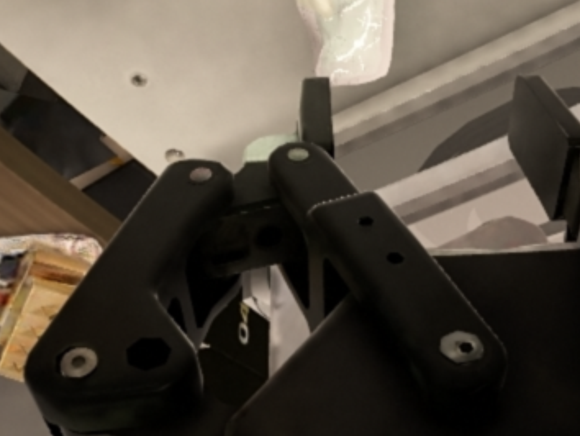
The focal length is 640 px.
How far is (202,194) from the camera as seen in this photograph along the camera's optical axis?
0.365 ft

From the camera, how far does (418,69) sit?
274 millimetres

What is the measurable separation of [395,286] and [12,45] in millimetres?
241

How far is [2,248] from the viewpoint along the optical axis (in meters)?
0.51

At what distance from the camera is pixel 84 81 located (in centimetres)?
27.8

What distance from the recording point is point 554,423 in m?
0.07

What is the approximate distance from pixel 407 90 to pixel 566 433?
0.731 ft

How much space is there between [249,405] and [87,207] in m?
0.45

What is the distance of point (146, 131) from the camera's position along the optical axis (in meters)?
0.30

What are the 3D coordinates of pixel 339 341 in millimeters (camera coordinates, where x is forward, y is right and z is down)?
(85, 7, 17)

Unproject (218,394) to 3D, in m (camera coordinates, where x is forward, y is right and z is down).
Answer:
(1.226, -0.140, 0.351)

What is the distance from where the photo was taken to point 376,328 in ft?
0.28

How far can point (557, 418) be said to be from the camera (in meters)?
0.07

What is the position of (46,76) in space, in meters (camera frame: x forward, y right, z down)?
(0.275, -0.114, -0.064)

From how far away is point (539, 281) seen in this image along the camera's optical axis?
0.09 m
